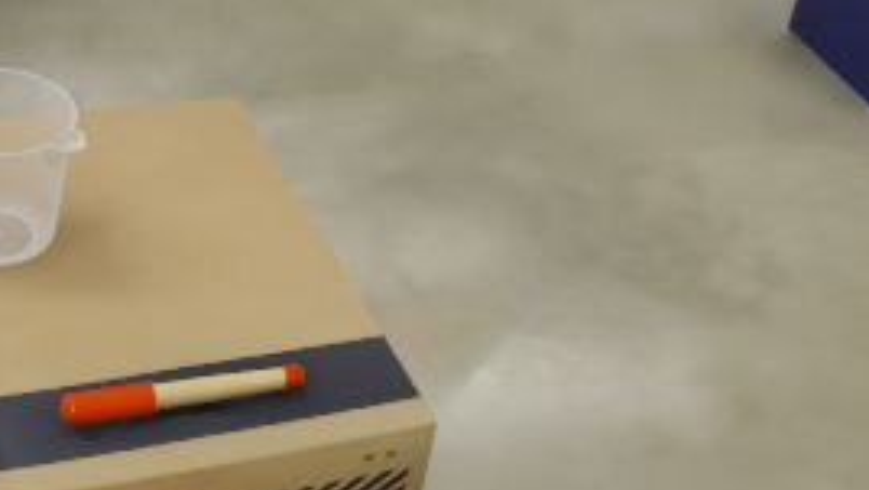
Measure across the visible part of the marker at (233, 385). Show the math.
Actual size ≈ 8.2 cm
Endpoints: (156, 396), (304, 375)
Size in the image = √((304 − 156)² + (396 − 375)²) = 149 px
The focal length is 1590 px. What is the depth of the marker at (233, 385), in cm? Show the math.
Distance from the camera = focal length × actual size / size in the image = 1590 × 8.2 / 149 = 87.5 cm
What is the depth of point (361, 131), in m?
2.360
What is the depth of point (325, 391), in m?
0.848
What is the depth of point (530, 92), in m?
2.515
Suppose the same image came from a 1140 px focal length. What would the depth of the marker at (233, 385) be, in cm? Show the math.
Distance from the camera = focal length × actual size / size in the image = 1140 × 8.2 / 149 = 62.7 cm
